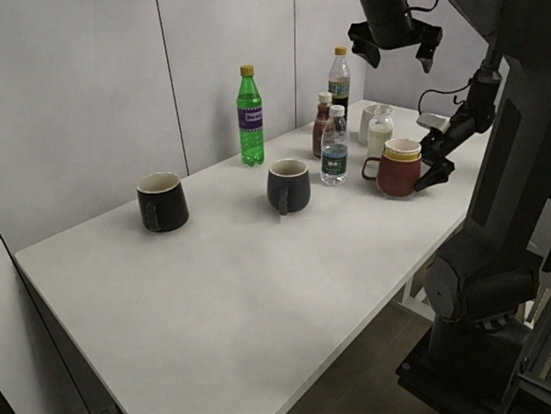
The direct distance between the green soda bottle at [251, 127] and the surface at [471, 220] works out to 64.5 centimetres.
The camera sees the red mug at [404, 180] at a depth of 81.4 centimetres.
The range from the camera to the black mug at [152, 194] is 72.0 centimetres.
